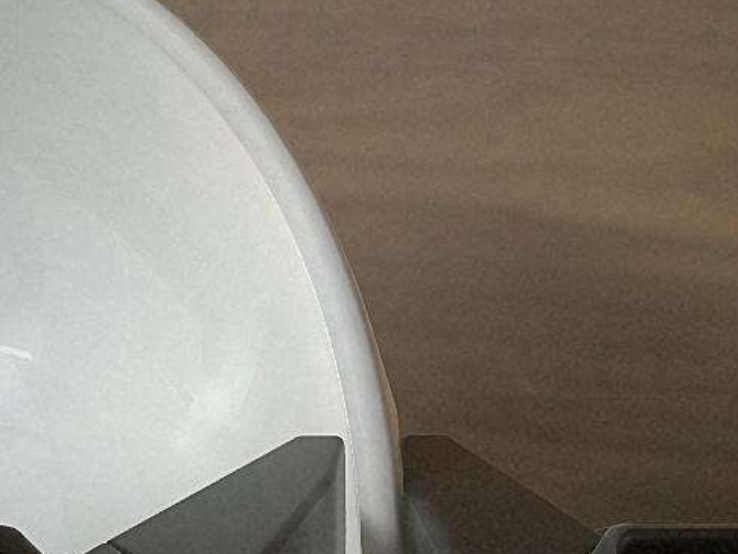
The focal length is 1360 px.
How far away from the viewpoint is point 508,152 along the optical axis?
0.265 m

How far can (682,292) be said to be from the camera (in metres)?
0.247

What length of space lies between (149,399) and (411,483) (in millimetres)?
73

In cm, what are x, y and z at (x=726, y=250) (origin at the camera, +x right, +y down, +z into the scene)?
(6.6, -0.5, 24.7)

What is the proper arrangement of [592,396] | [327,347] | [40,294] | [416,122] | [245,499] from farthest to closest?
[416,122]
[592,396]
[40,294]
[327,347]
[245,499]

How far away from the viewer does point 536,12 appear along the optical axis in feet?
0.900

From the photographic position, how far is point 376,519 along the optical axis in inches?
3.78

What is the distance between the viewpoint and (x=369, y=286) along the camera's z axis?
263 millimetres

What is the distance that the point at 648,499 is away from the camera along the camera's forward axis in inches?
9.29

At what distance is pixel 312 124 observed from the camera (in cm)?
27.9

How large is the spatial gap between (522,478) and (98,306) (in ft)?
0.338

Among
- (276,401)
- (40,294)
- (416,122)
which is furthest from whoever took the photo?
(416,122)

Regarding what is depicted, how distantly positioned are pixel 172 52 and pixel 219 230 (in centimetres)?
3.0

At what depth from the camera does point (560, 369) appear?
0.813 feet

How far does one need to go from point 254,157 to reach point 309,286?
0.053 ft

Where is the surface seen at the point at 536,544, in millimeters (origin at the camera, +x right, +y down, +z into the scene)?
(10, 16, 82)

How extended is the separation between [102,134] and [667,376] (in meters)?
0.130

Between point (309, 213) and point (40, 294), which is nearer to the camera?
point (309, 213)

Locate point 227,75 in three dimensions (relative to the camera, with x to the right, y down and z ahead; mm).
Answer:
(-12, -17, 113)

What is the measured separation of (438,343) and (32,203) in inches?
4.31

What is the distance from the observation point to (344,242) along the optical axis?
0.268 meters

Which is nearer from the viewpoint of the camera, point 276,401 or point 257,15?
point 276,401

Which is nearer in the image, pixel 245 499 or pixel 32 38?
pixel 245 499
